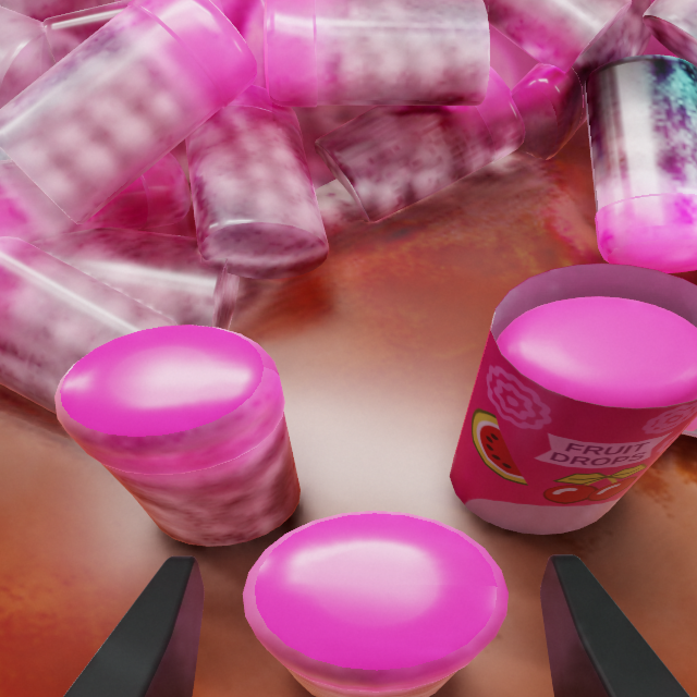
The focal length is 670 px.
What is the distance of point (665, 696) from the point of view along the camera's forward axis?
3.06 inches

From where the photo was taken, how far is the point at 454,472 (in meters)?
0.158

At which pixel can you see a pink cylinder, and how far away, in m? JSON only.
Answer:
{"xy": [576, 466], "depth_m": 0.122}

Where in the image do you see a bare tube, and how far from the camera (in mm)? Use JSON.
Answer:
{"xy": [387, 578], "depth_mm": 91}

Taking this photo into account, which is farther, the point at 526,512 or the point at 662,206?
the point at 662,206

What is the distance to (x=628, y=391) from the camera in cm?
10.6

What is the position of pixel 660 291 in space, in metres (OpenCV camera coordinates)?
(0.056, -0.010, 0.119)

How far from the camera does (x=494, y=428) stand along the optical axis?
0.406 feet

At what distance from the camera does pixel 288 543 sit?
95mm

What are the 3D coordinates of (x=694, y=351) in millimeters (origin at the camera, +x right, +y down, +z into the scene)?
(57, 0, 109)

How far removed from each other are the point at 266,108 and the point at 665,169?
0.115 metres

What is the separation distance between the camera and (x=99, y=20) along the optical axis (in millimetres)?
187

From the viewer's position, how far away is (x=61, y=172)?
0.161 metres

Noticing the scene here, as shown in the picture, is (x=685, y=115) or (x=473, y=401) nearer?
(x=473, y=401)

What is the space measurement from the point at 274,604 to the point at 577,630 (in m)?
0.040

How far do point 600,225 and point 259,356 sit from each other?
0.120 metres

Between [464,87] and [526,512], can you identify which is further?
[464,87]

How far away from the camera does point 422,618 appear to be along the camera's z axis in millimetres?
88

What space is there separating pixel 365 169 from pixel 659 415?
12.9 cm
